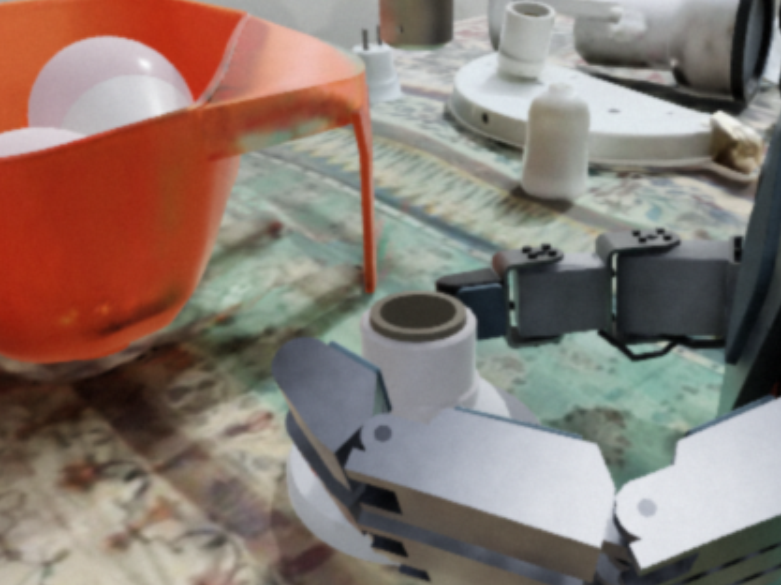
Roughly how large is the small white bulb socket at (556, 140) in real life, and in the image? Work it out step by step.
Actual size ~ 7.1 cm
Edges: (552, 198), (562, 82)
Size in the image = sqrt((562 - 552)**2 + (198 - 82)**2) = 116 px
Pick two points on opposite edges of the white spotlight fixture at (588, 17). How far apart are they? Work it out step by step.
Actual size ~ 25.0 cm
Edges: (487, 6), (773, 39)
Size in the image = sqrt((773 - 487)**2 + (39 - 6)**2) = 288 px
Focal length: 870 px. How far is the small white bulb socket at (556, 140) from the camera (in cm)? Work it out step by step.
Distance from the camera = focal length * actual size / size in the image = 870 * 7.1 / 116 = 53.2 cm
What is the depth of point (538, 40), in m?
0.676
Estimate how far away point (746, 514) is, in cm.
17.9
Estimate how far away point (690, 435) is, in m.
0.188
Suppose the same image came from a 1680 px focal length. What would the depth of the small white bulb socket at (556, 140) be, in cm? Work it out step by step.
Distance from the camera = focal length * actual size / size in the image = 1680 * 7.1 / 116 = 102.8 cm
